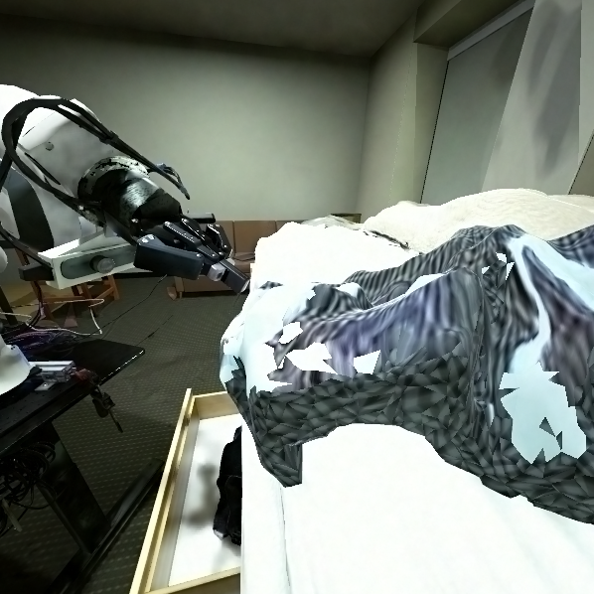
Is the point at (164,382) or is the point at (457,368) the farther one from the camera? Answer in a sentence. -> The point at (164,382) is more distant.
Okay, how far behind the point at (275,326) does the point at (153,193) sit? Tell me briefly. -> by 12cm
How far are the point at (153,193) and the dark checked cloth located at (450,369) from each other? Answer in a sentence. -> That's roughly 31cm.
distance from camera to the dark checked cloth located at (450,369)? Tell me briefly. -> Maybe 10cm.
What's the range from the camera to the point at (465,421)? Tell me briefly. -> Maybe 11cm.
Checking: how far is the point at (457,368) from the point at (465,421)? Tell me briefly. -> About 4cm, straight-line.
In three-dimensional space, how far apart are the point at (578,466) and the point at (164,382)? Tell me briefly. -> Approximately 207cm.
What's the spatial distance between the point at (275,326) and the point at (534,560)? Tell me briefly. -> approx 15cm
